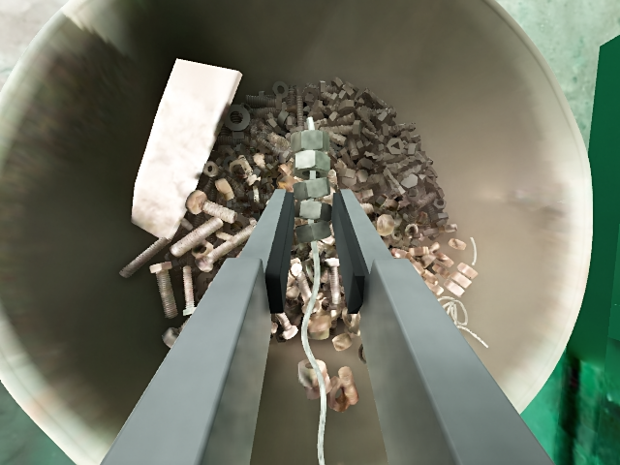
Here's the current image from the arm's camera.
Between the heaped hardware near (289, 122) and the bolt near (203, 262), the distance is 13.7 centimetres.
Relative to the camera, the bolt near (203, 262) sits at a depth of 15.8 centimetres.
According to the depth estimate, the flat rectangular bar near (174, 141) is 14.5 centimetres from the camera.
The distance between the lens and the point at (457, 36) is 15.0 centimetres.
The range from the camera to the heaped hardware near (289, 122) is 18.4 centimetres.
